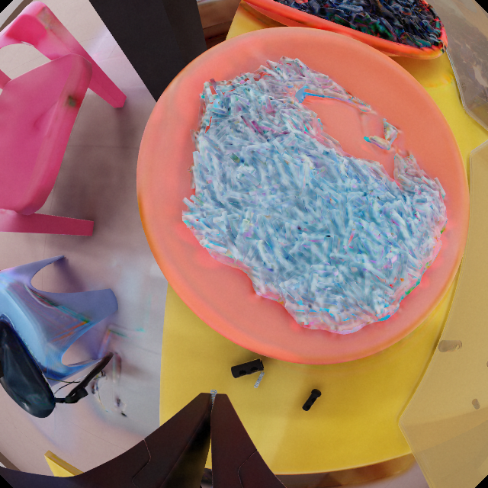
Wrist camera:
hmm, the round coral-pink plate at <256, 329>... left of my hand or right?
Right

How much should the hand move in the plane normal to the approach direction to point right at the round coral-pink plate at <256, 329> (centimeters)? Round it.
2 cm right, 2 cm up

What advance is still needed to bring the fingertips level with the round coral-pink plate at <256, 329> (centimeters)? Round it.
Roughly 3 cm

